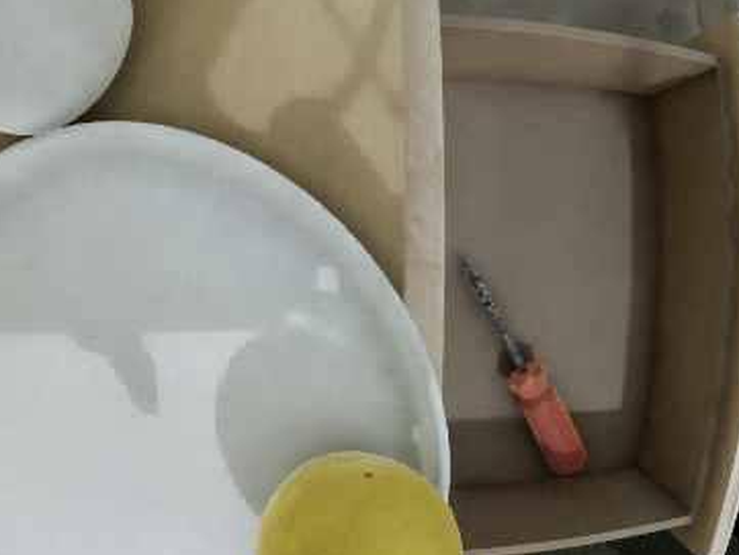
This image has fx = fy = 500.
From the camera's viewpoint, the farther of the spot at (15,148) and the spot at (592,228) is the spot at (592,228).
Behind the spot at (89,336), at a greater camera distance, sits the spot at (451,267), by 0.18 m.
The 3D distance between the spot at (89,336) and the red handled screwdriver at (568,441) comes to 0.32 m.
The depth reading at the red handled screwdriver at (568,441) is 0.34 m.
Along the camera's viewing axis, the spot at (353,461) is 0.15 m out.
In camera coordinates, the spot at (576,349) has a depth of 0.36 m.
